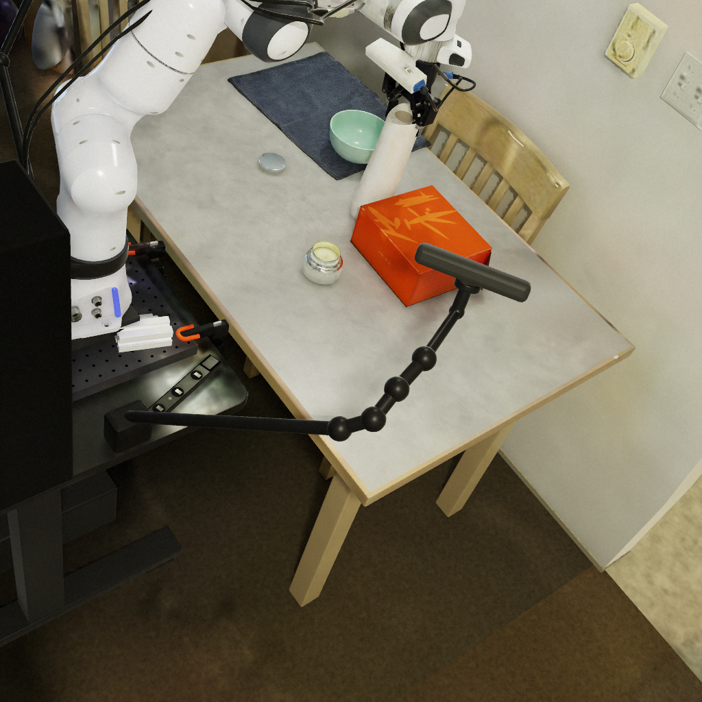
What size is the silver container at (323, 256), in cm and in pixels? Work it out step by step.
Actual span: about 9.1 cm
Edges: (316, 284), (329, 242)
Span in pixels = sqrt((329 - 316)^2 + (284 - 242)^2) = 44 px
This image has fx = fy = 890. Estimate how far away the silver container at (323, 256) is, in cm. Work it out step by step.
Depth = focal length * actual span / span in pixels = 890 * 9.1 / 44 = 184.1 cm
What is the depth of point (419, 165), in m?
2.15
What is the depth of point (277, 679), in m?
2.03
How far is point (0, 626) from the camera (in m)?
1.88
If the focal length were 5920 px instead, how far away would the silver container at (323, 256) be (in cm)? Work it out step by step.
Depth = focal length * actual span / span in pixels = 5920 * 9.1 / 44 = 1224.4 cm
